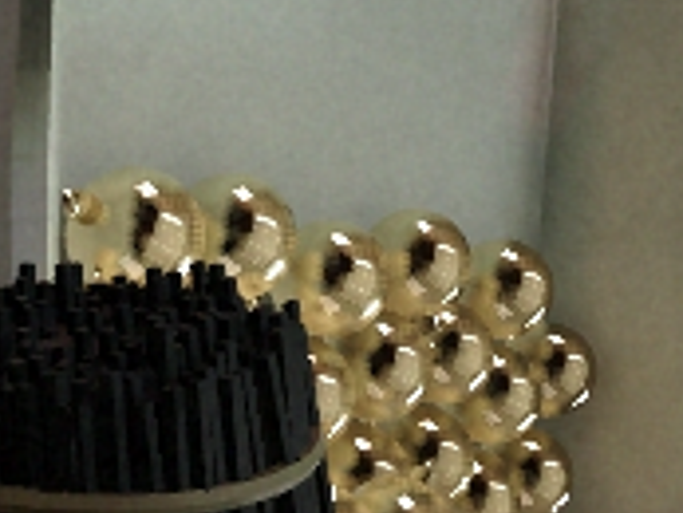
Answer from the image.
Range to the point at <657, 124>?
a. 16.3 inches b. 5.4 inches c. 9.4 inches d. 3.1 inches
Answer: a.
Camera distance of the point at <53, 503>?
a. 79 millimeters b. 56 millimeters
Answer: a.
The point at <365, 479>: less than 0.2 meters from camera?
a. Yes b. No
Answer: b.
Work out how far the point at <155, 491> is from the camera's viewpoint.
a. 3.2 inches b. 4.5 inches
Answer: a.
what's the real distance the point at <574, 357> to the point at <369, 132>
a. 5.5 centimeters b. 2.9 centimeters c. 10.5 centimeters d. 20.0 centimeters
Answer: c.
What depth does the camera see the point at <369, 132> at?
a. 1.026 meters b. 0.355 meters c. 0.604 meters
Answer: b.
